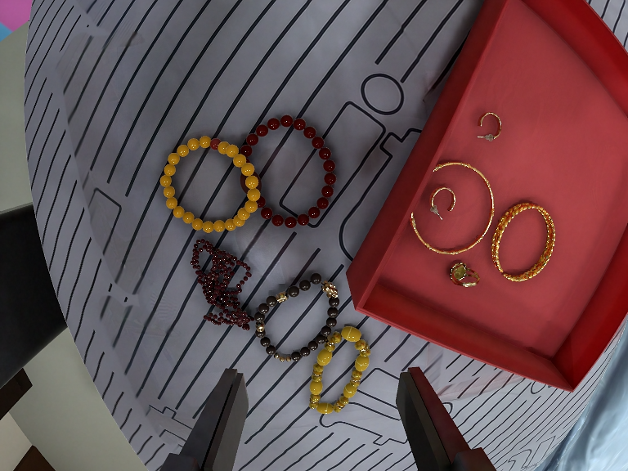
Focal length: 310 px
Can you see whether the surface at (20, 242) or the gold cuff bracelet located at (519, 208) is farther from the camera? the surface at (20, 242)
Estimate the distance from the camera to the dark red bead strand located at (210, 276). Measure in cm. 19.7 cm
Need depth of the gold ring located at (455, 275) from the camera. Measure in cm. 19.8 cm
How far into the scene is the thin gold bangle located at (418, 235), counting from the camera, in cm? 19.0 cm
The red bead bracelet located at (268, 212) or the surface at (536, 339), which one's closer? the red bead bracelet located at (268, 212)
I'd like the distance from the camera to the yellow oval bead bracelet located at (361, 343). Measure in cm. 20.7 cm
